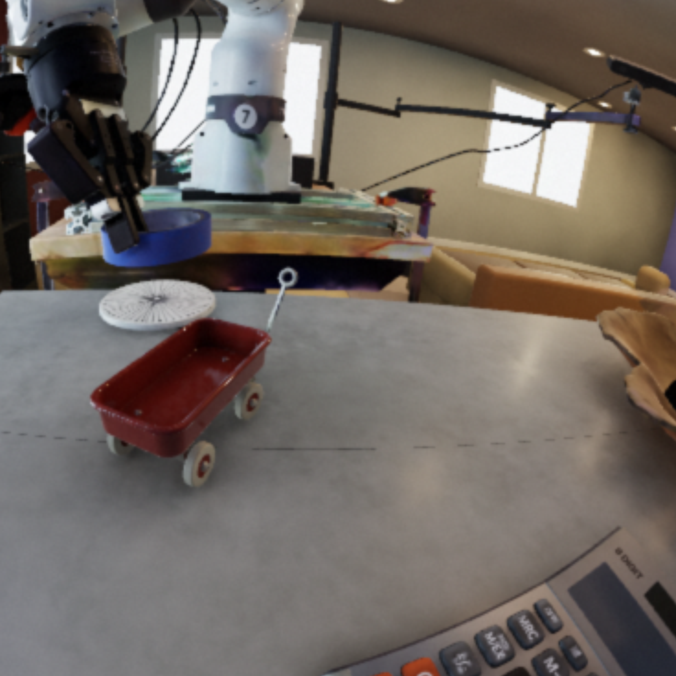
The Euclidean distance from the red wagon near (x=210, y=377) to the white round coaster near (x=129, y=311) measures 6in.
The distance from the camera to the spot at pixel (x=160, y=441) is 6in.
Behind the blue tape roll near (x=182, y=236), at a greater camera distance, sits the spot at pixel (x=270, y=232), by 11in.
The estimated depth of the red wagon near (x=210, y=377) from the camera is 8in.
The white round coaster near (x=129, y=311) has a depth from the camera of 12in.
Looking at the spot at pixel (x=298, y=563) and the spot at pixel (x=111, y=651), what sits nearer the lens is the spot at pixel (x=111, y=651).
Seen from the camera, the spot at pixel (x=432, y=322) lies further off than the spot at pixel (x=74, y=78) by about 7in.
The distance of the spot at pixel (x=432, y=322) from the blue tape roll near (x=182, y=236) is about 9in.
